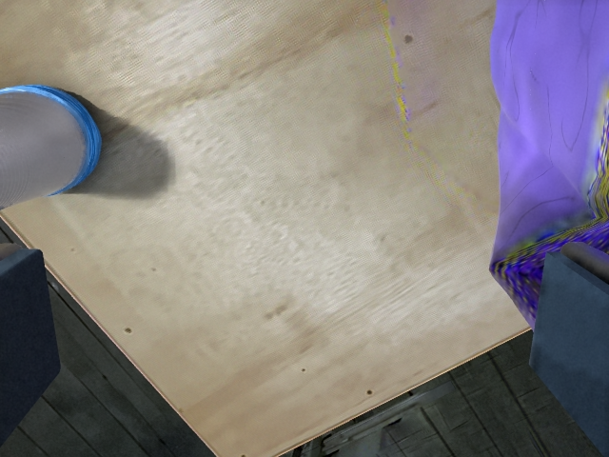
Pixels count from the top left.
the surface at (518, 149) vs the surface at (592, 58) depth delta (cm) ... 7.3
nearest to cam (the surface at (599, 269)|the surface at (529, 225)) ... surface at (599, 269)
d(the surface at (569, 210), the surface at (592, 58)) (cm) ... 3.7
